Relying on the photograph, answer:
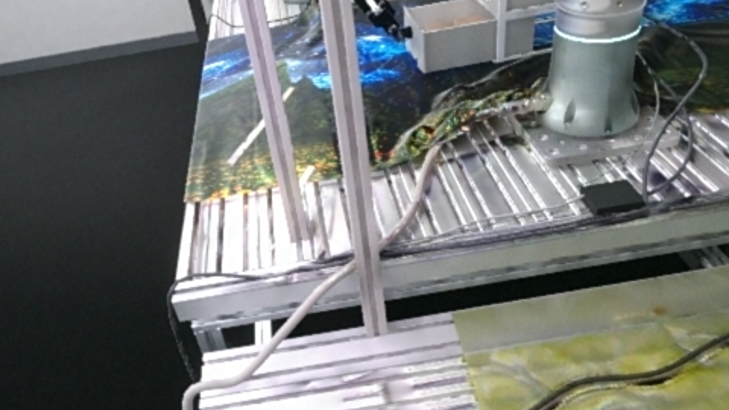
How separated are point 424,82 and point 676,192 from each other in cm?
53.8

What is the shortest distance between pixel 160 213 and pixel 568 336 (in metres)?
1.791

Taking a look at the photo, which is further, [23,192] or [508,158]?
[23,192]

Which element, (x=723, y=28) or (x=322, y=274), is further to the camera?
(x=723, y=28)

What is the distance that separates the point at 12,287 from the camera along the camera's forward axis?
2.020m

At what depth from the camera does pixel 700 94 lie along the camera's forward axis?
1.128 metres

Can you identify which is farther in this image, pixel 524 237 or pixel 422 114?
pixel 422 114

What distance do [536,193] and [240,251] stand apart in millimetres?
456

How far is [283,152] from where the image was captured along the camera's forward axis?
2.702 feet

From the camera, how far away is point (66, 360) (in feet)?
5.708

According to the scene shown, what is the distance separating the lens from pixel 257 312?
0.894 metres

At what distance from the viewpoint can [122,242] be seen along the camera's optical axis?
2167mm

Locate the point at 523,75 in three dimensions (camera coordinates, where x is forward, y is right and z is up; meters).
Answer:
(1.253, 0.315, 0.261)

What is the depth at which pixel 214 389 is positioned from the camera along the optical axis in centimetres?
81.4

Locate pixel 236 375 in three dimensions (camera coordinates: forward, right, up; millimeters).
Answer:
(821, -176, -233)

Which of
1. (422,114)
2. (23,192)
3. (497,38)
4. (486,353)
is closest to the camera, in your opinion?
(486,353)

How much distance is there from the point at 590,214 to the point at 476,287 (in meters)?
0.968

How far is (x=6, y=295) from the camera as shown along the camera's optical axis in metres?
1.992

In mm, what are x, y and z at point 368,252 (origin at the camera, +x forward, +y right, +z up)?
(795, 3, -62)

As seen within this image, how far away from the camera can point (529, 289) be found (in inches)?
71.48

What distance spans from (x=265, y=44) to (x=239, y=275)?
31.8 centimetres

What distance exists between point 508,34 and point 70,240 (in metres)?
1.740

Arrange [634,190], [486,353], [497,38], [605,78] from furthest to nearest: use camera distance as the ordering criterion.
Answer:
[497,38], [605,78], [634,190], [486,353]
